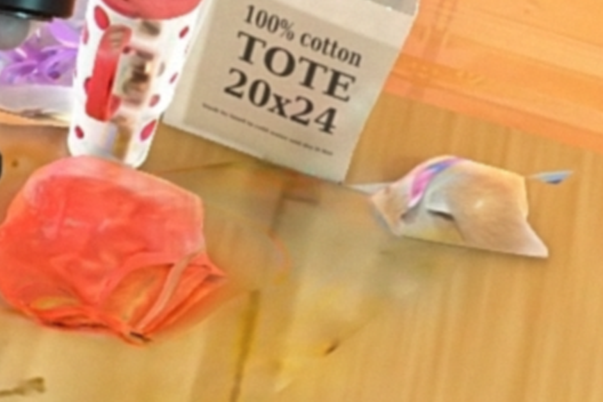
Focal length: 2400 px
Is the orange plastic bag @ [104, 217] more than 0.08 m in width?
Options: Yes | No
Yes
